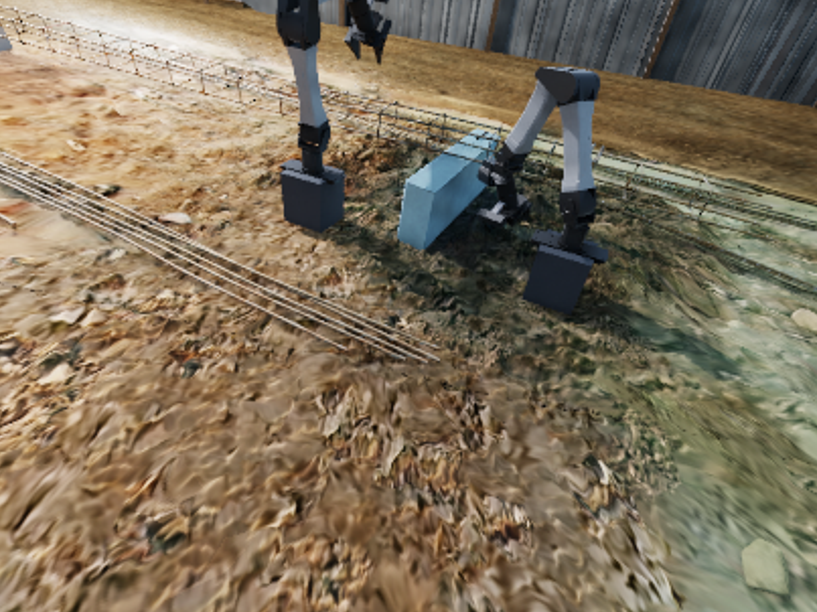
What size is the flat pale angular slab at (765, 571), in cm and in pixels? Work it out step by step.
Real size ≈ 8.5 cm
Edges: (760, 539), (769, 593)
Size in the image = √((769 - 760)² + (593 - 539)²) = 55 px
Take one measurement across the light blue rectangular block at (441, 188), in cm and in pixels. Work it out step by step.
Real size ≈ 34.5 cm
Edges: (397, 232), (470, 160)
Size in the image = √((470 - 397)² + (232 - 160)²) = 103 px
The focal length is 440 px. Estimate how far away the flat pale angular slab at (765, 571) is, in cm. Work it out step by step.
Depth = focal length × real size / size in the image = 440 × 8.5 / 55 = 68.0 cm
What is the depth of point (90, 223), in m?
1.264
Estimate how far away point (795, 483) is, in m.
0.863
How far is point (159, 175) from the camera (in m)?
1.581
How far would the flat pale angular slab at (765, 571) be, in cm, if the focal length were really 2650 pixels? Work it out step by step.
Depth = focal length × real size / size in the image = 2650 × 8.5 / 55 = 409.5 cm
